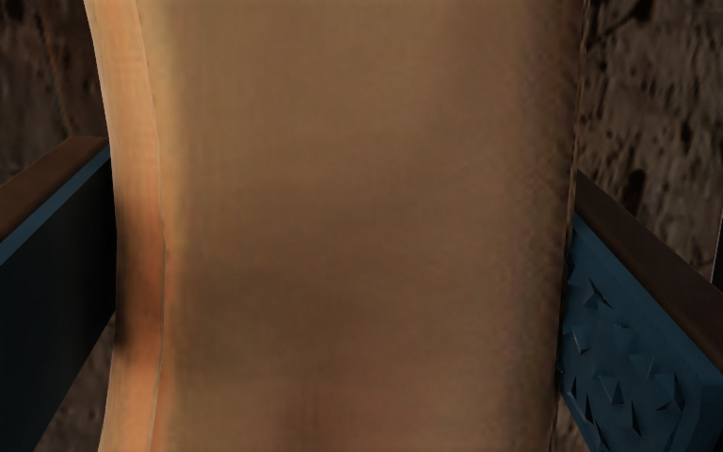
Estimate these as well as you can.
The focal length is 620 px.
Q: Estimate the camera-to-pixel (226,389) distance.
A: 6.8 centimetres.
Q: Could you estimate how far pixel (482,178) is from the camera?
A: 6.6 centimetres.
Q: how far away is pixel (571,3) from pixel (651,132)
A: 20.8 centimetres.
